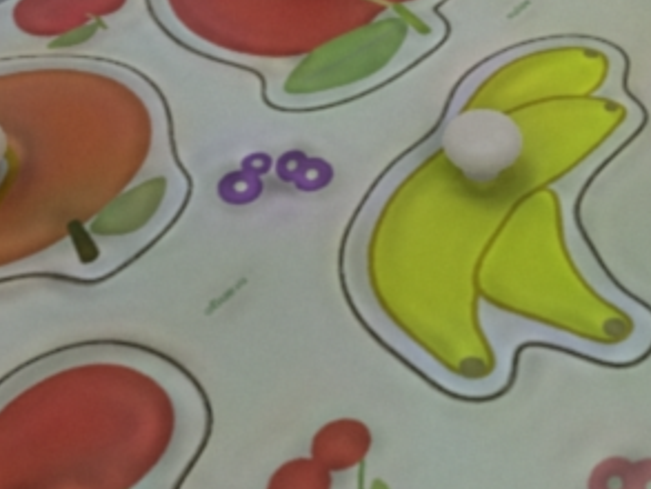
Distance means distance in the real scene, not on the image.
the spot at pixel (525, 63) distance from the spot at pixel (154, 327) ... 78 millimetres
closer to camera (the spot at pixel (216, 376) vs the spot at pixel (525, 63)) ... the spot at pixel (216, 376)
distance from camera to the spot at pixel (583, 212) ... 142 millimetres
more distant: the spot at pixel (261, 85) or the spot at pixel (158, 241) ... the spot at pixel (261, 85)
